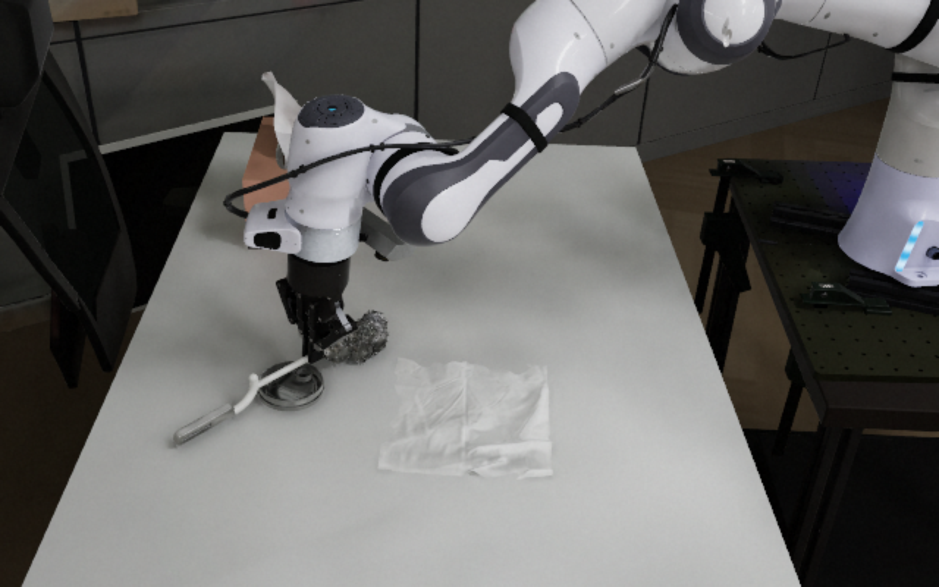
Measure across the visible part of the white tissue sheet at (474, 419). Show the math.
Real size ~ 18.8 cm
Opposite edges: (397, 415), (548, 423)
Size in the image = sqrt((548 - 397)**2 + (423 - 415)**2) = 151 px
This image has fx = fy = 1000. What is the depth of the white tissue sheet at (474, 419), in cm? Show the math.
Distance from the camera = focal length * real size / size in the image = 1000 * 18.8 / 151 = 124.5 cm
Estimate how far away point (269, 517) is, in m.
1.089
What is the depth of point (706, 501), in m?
1.144
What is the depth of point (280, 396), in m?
1.250
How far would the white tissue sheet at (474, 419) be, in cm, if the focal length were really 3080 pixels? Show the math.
Distance from the camera = focal length * real size / size in the image = 3080 * 18.8 / 151 = 383.5 cm
